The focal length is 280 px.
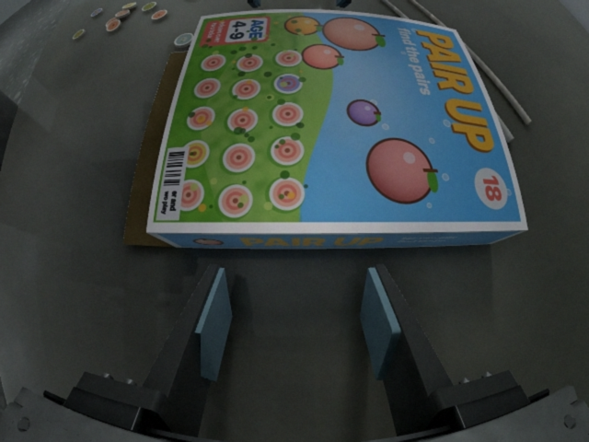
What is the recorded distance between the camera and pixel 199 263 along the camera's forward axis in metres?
0.142

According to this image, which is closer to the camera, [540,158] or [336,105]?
[336,105]

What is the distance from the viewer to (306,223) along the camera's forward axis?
0.363 feet

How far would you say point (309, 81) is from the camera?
5.15 inches

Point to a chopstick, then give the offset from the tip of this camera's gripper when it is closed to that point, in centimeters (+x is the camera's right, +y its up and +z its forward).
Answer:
(497, 80), offset (17.1, 15.1, 5.4)

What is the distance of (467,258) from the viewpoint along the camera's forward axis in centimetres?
14.2

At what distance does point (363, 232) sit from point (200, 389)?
0.278 ft

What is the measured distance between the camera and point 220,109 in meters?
0.126

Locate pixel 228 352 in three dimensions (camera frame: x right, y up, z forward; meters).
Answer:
(-0.033, -0.066, 0.130)

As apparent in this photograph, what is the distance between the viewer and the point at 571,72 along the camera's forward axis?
0.200 metres

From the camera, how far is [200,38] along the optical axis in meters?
0.143

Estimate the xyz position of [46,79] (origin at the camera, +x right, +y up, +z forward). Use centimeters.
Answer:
(-26.8, 15.3, 19.3)

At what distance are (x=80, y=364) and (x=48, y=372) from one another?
0.038m

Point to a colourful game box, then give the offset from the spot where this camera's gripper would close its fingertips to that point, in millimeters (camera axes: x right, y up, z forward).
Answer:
[325,118], offset (13, 80, 3)

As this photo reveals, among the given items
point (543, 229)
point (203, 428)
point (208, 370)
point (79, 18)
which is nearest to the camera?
point (208, 370)

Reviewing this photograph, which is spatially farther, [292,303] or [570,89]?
[570,89]

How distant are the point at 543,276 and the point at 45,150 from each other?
39.1cm

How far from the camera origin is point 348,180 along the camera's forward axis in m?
0.116

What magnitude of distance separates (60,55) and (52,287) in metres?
0.265
